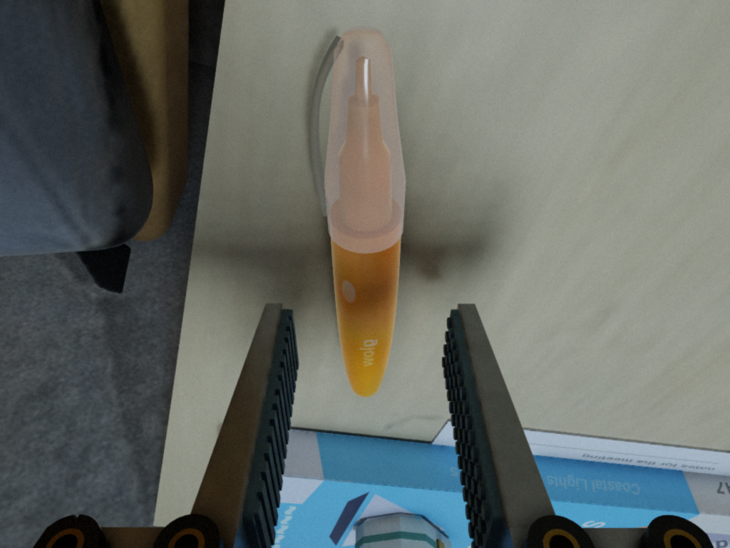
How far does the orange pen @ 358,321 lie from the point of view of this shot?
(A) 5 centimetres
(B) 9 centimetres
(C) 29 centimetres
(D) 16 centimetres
D
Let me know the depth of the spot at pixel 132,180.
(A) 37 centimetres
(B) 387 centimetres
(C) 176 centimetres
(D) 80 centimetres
A
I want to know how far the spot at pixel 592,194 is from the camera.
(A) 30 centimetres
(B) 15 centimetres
B
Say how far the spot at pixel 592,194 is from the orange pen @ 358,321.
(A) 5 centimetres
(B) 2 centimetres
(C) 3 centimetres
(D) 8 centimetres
D
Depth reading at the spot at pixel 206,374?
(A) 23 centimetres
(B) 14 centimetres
A
